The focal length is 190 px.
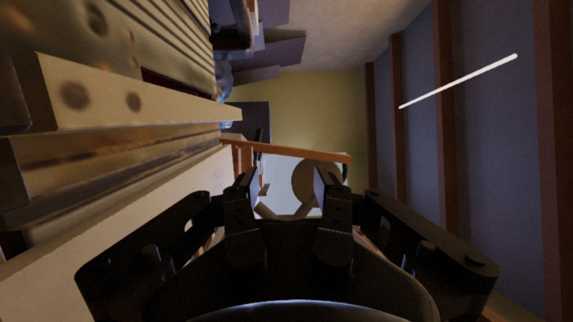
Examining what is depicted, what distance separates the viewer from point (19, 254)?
103 millimetres

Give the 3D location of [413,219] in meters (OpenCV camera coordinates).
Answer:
(0.056, 0.026, 0.085)

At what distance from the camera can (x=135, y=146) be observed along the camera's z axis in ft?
0.604

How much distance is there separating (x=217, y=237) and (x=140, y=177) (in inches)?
10.44

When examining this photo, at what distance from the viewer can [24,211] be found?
0.107 m

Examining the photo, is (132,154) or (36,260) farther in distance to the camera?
(132,154)

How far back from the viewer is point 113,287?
6.2 centimetres

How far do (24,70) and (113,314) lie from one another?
0.089m

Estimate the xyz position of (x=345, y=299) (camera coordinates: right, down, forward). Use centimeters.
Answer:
(1.6, 3.8, 5.3)

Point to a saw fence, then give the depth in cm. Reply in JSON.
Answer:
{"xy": [43, 94], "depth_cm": 6.9}

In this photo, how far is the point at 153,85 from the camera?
129 millimetres

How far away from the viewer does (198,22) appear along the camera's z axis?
14.51 inches

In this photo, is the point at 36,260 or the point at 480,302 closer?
the point at 480,302

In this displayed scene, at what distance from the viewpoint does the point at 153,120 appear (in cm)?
12.8

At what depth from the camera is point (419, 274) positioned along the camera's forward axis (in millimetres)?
68

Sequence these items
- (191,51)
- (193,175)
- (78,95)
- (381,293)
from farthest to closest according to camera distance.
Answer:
1. (191,51)
2. (193,175)
3. (78,95)
4. (381,293)

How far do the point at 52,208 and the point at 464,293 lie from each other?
211 millimetres

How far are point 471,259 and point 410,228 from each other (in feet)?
0.065
